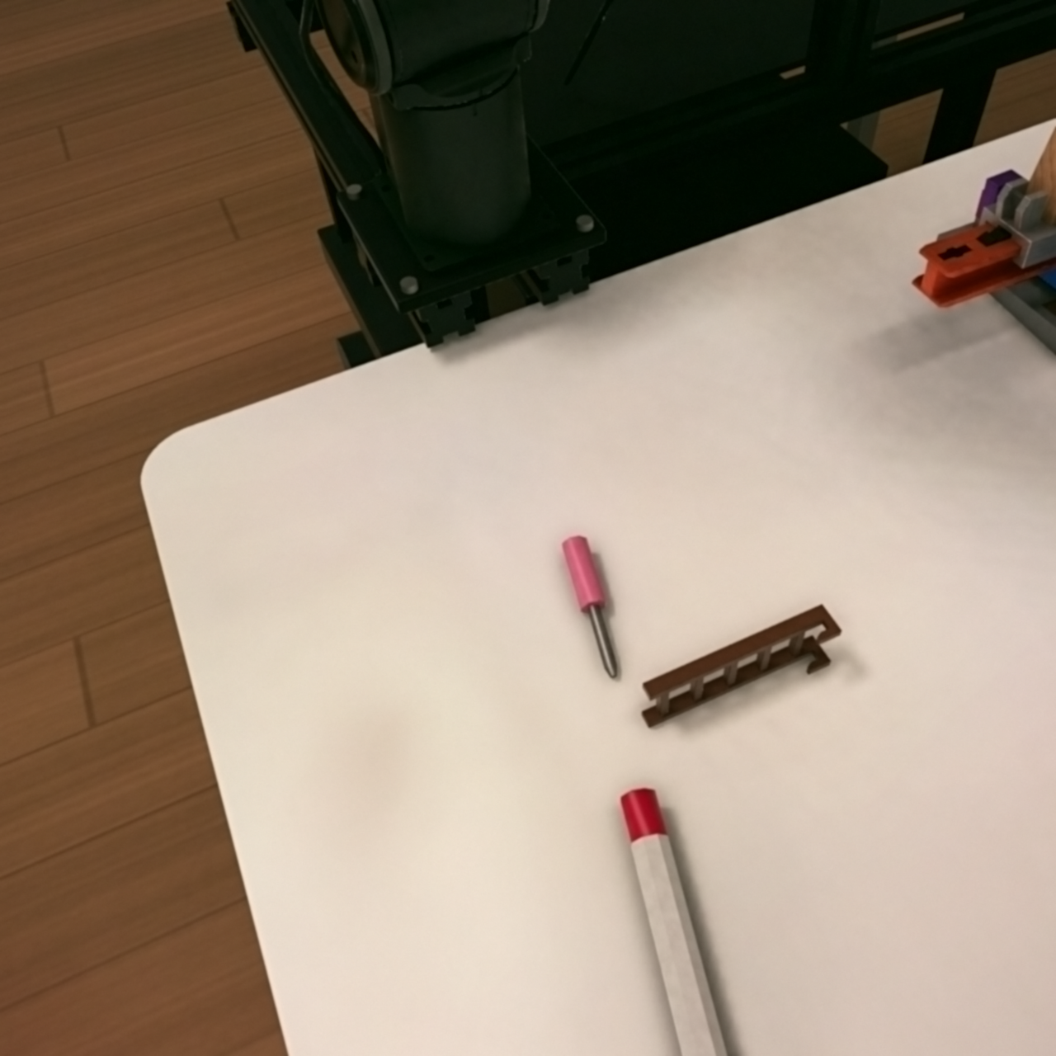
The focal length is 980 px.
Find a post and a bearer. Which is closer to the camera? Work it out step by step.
Post: at (694, 1015), depth ~ 33.1 cm
Bearer: at (981, 249), depth ~ 46.6 cm
Depths: 33.1 < 46.6
Closer to the camera: post
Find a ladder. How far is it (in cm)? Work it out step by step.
Location: (792, 628)
Endpoints: (641, 715), (840, 628)
Apparent size = sqrt((840 - 641)**2 + (715 - 628)**2) = 217 px
True size ~ 8.9 cm
Distance = focal length * true size / apparent size = 980 * 8.9 / 217 = 40.2 cm
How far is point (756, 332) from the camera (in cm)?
54.6
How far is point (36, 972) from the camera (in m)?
1.101
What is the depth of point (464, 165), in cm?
48.9
